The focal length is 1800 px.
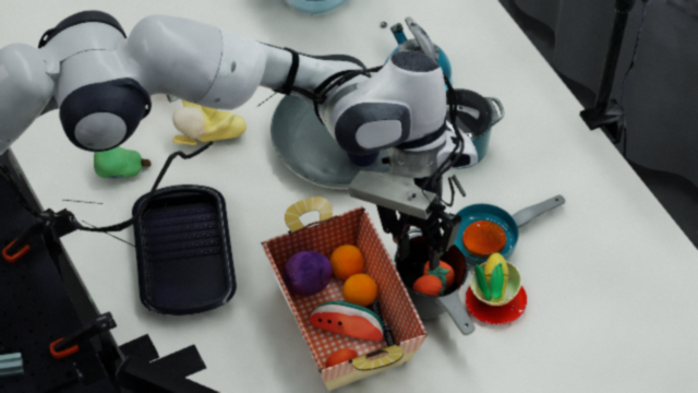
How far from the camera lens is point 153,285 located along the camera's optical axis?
114.87 inches

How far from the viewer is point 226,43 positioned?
245.0 centimetres

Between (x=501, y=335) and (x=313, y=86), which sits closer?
(x=313, y=86)

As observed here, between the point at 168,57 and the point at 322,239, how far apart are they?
0.585m

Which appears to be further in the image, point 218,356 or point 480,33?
point 480,33

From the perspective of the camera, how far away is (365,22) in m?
3.265

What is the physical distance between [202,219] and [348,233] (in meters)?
0.258

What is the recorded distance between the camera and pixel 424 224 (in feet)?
8.898

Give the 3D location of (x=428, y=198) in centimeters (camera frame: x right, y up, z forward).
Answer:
(11.4, -0.2, 259.7)

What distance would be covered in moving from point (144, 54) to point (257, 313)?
0.626 metres

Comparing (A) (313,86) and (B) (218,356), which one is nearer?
(A) (313,86)

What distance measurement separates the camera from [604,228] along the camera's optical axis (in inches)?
117.72

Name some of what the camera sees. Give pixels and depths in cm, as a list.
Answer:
- black roasting pan [189,282]: 292.2 cm
- orange toy fruit [345,258]: 288.9 cm
- watermelon slice plush [372,326]: 283.2 cm
- purple plush [310,270]: 283.5 cm

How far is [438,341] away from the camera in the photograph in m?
2.858

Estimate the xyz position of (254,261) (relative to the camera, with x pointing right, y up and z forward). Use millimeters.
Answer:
(-154, -106, 2950)

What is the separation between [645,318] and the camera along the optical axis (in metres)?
2.884

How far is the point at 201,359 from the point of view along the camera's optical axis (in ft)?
9.307

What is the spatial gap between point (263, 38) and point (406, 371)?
0.737m
